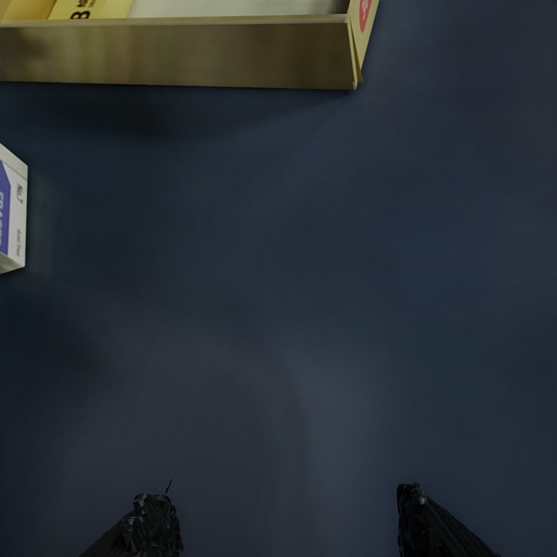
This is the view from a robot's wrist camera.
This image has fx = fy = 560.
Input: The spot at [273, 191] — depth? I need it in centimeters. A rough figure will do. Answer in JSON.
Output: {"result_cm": 17}
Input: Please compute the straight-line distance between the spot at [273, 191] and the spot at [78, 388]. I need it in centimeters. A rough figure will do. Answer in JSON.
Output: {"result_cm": 8}
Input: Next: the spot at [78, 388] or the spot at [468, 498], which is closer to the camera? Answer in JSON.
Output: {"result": "spot at [468, 498]"}
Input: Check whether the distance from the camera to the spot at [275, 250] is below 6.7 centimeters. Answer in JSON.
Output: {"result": false}
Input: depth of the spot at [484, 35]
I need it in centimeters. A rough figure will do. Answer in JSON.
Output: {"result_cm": 17}
